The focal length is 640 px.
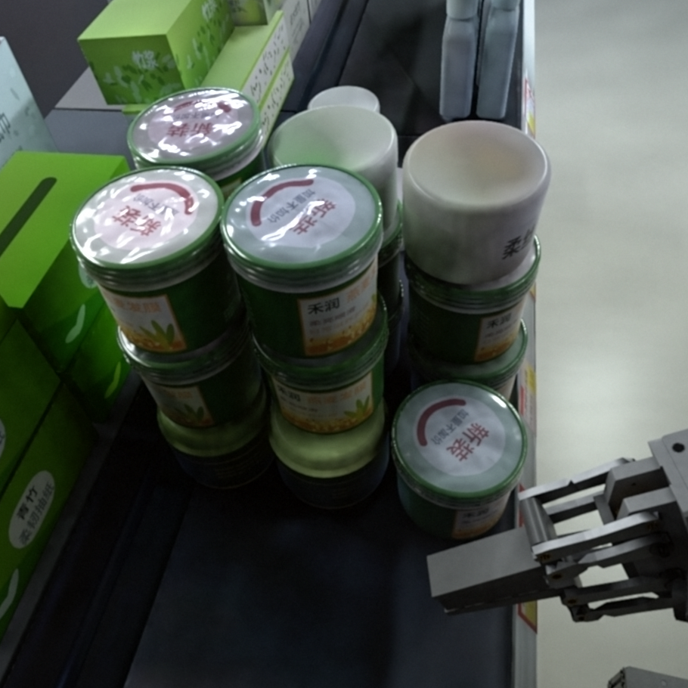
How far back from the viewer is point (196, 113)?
1.484 ft

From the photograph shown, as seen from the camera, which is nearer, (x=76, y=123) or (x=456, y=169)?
(x=456, y=169)

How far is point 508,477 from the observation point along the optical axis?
1.527ft

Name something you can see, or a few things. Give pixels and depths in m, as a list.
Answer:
- leafy tissue box (137, 48): 0.676 m
- pale blue bottle (464, 17): 0.780 m
- white jar (450, 255): 0.426 m

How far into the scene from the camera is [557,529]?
181.2cm

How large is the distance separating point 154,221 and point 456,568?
0.262 metres

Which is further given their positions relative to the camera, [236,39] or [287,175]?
[236,39]

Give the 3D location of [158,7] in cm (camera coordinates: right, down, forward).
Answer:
(-21.6, -39.1, 70.3)

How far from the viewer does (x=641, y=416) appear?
199.9 cm

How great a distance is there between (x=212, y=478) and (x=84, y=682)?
0.175m

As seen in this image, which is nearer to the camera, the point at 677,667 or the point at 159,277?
the point at 159,277

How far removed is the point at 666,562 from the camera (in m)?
0.325

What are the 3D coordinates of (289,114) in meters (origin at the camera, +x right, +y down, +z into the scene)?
(-0.075, -0.320, 0.865)

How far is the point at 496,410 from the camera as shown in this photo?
1.634 ft

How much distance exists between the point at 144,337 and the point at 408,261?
196 millimetres

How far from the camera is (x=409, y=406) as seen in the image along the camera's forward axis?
1.657ft

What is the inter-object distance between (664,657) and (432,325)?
1509mm

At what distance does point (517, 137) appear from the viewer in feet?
1.406
